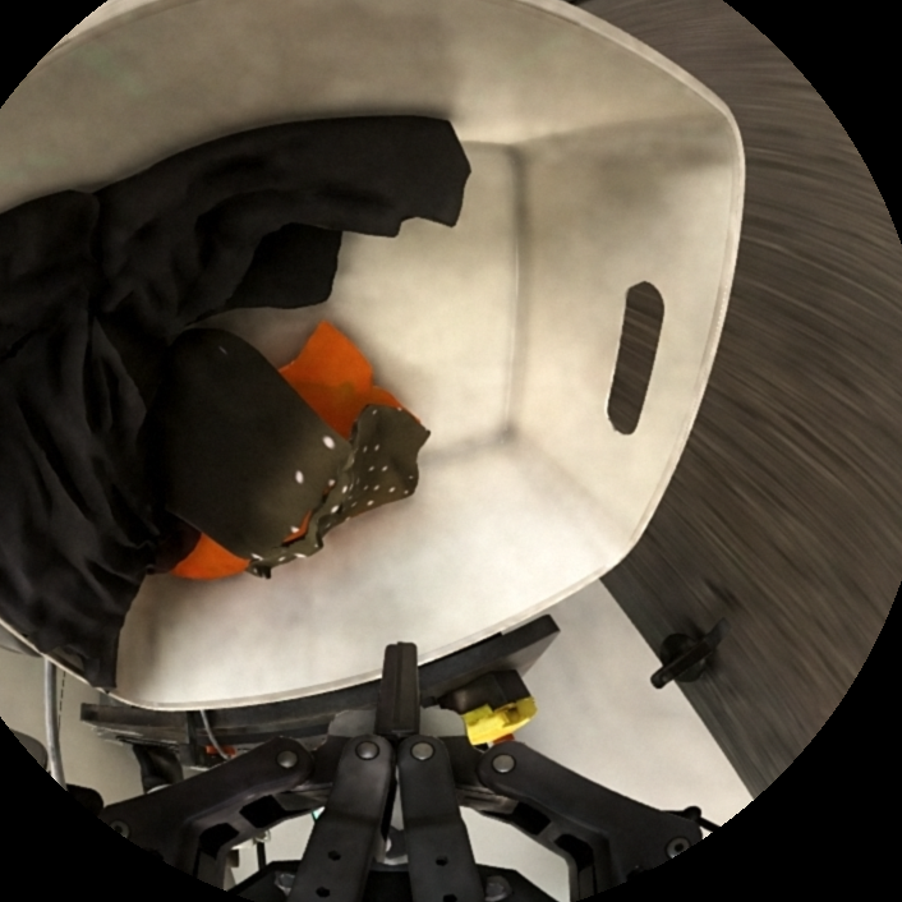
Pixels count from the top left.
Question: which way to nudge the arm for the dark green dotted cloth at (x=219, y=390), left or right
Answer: left

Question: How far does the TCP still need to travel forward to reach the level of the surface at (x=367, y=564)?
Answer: 13.6 cm

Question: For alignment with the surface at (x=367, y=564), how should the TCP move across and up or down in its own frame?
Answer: left by 3.0 cm; down by 4.6 cm

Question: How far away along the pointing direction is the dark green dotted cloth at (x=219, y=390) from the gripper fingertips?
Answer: 7.9 cm

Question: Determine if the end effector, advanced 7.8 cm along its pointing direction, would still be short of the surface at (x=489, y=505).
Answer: yes

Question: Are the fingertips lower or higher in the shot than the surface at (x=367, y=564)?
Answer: lower

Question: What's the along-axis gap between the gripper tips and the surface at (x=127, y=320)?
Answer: 4.3 cm

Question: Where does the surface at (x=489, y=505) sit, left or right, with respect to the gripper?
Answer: right

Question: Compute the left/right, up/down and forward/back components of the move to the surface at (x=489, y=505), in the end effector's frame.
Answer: right by 6.6 cm; down by 1.6 cm; forward by 17.8 cm

